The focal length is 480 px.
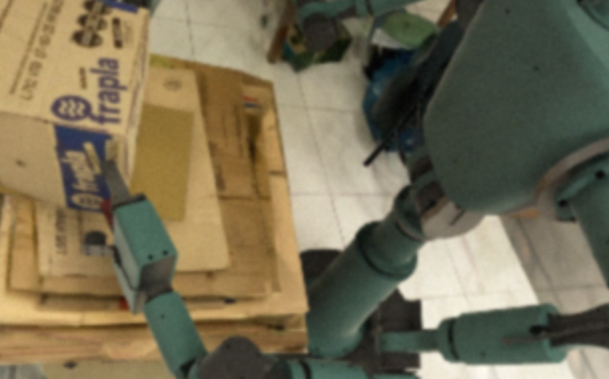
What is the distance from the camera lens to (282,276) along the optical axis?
854mm

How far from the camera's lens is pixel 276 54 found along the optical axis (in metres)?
2.39

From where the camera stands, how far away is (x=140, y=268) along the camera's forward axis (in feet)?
1.66

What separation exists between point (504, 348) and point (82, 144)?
1.781ft

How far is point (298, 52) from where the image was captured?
2.40m

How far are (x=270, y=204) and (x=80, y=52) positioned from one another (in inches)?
16.22

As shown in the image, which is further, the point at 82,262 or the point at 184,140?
the point at 184,140

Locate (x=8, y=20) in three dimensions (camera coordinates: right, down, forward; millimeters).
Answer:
(-358, -203, 612)

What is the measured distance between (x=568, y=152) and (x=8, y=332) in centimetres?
78.6

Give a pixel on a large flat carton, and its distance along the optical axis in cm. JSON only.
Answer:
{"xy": [292, 288], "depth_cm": 84.9}

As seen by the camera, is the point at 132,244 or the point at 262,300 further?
the point at 262,300

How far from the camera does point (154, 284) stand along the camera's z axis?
0.55 meters

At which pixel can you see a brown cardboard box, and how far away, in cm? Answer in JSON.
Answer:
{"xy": [32, 98], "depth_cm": 56.1}

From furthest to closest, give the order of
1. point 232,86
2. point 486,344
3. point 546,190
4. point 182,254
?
1. point 232,86
2. point 182,254
3. point 546,190
4. point 486,344

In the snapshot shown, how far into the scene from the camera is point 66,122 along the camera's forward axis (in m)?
0.56

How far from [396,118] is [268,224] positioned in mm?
1484

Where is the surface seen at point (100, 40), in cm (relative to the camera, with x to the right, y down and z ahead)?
(-26.1, -18.9, 64.5)

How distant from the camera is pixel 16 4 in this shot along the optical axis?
2.070 ft

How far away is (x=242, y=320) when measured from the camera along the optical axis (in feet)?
2.69
